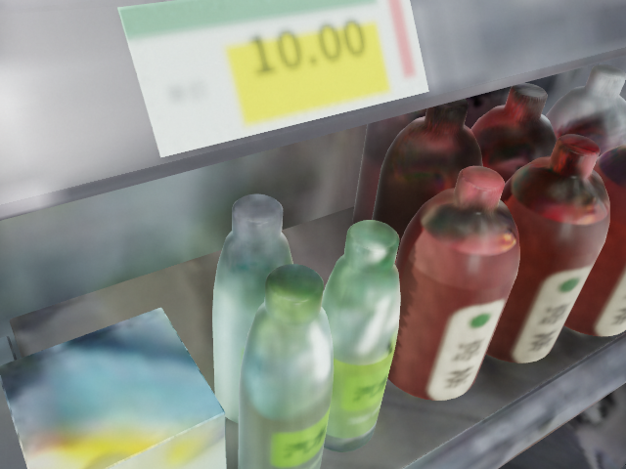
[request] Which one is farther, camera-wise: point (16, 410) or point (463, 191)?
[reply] point (463, 191)
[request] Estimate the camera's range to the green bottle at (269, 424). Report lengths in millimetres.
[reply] 365 millimeters
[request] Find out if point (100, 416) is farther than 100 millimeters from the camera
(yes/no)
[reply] yes
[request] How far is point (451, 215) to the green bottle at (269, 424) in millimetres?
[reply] 188 millimeters
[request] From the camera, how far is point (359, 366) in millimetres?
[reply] 400 millimeters
